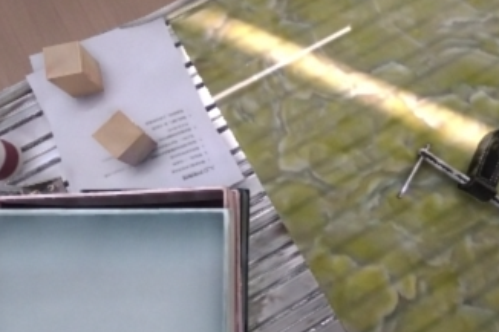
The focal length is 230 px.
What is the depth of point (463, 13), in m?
0.394
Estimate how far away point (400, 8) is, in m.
0.392
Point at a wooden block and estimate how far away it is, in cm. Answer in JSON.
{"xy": [120, 143], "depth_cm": 30.1}
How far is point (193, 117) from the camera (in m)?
0.358
